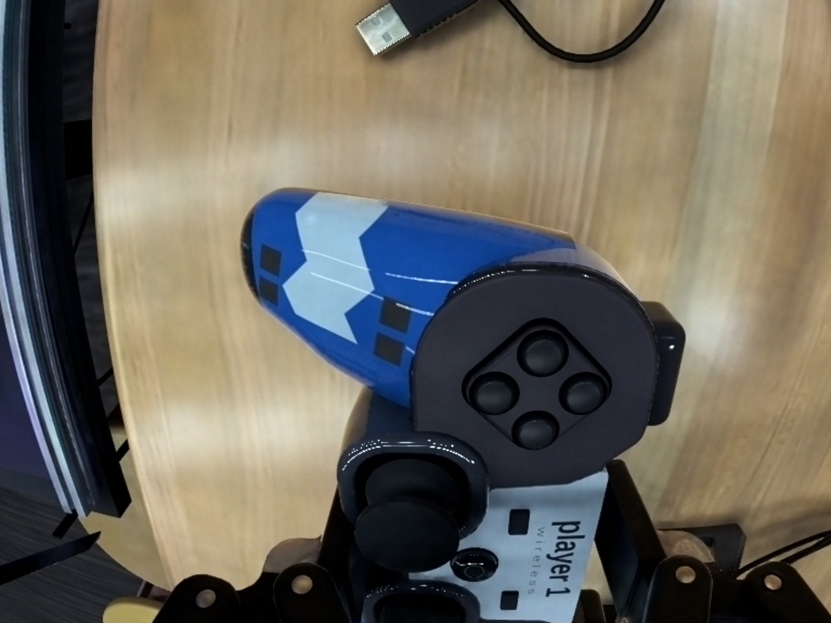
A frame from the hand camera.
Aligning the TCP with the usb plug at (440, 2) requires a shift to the left.
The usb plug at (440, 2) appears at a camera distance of 131 mm.
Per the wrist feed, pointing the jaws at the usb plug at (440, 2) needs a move up.
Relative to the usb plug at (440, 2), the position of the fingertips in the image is lower.
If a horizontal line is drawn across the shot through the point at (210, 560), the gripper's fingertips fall above it.
